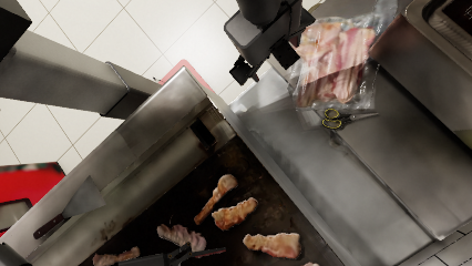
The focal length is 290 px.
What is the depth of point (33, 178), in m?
1.790
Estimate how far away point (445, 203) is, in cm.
75.0
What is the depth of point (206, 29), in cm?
178.6
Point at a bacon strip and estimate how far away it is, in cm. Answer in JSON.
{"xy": [105, 258], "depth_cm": 78.6}
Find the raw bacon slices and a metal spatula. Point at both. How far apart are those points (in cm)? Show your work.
Raw bacon slices: at (319, 75), depth ≈ 83.6 cm
Metal spatula: at (82, 204), depth ≈ 76.5 cm
Gap in the image plane ≈ 73.9 cm
Depth gap = 83.6 - 76.5 = 7.1 cm
Distance = sqrt(gap in the image plane^2 + depth gap^2) = sqrt(73.9^2 + 7.1^2) = 74.2 cm
